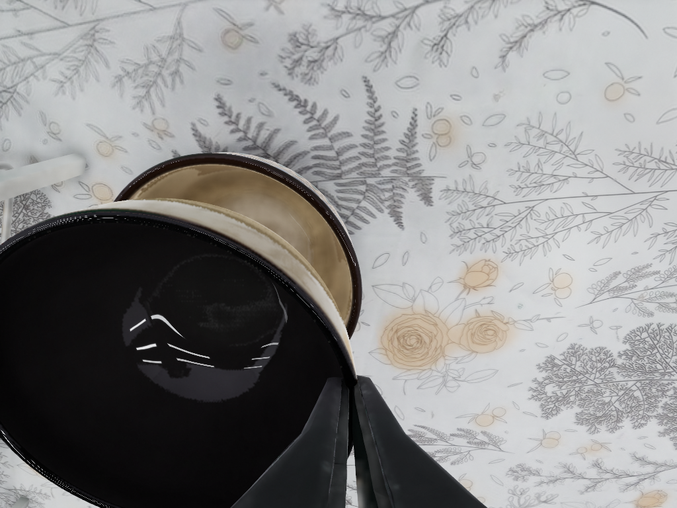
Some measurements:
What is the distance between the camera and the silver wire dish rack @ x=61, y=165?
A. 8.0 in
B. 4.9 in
A. 8.0 in
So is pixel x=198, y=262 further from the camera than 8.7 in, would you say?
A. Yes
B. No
B. No
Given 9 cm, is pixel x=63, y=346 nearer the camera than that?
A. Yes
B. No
B. No
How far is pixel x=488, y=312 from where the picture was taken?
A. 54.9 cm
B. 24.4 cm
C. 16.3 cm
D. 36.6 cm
B. 24.4 cm
